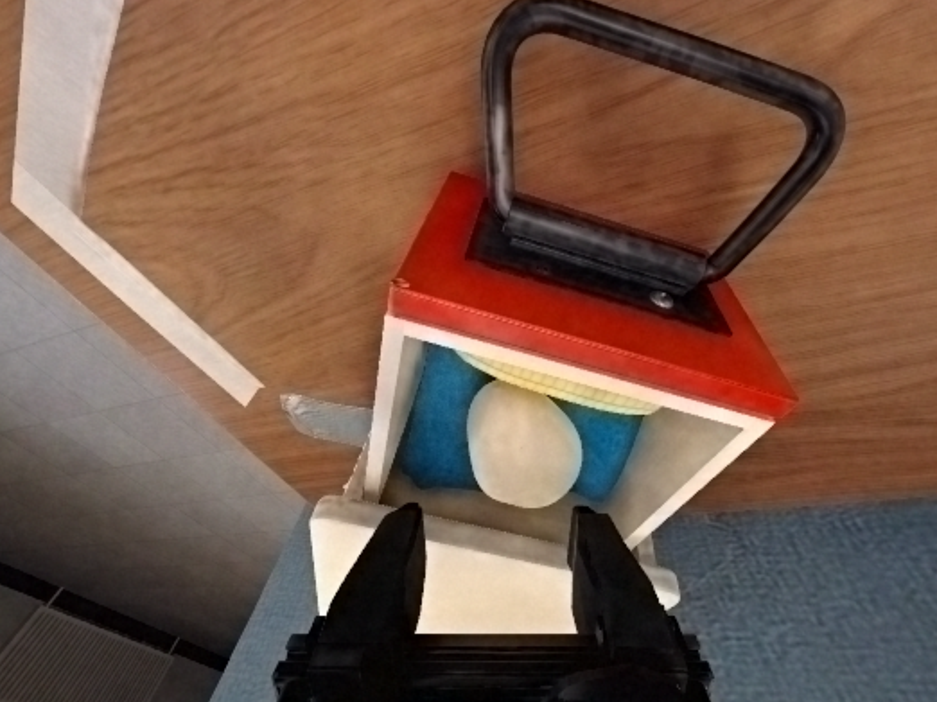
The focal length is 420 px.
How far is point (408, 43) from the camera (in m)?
0.142
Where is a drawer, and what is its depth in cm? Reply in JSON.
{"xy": [521, 304], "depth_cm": 11.1}
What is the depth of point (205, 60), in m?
0.151
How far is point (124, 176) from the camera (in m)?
0.184
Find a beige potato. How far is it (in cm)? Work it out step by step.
Position in the image: (517, 424)
Opposite edges: (466, 429), (579, 467)
Size in the image = √((579 - 466)² + (467 - 429)²) = 119 px
True size ≈ 4.5 cm
Depth = focal length · true size / size in the image = 420 · 4.5 / 119 = 15.9 cm
